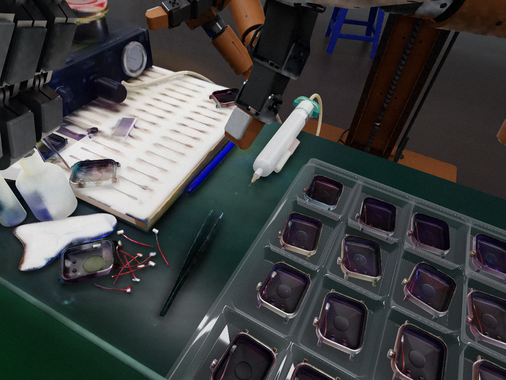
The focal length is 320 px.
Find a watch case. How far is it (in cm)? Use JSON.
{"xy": [413, 347], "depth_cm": 26.0}
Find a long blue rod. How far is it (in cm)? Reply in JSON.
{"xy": [219, 158], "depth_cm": 39.8}
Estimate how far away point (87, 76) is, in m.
0.424
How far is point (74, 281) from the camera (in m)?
0.275
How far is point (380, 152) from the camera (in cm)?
100.9
